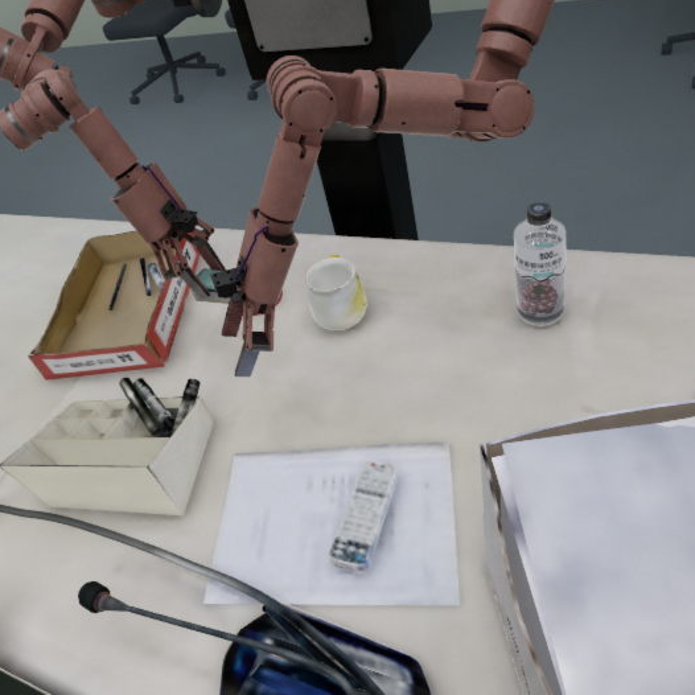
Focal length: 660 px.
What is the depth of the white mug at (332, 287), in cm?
108.5
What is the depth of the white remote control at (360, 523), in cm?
83.5
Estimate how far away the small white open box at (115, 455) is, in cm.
89.3
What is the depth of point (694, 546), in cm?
48.9
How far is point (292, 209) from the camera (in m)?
0.716
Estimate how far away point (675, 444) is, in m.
0.536
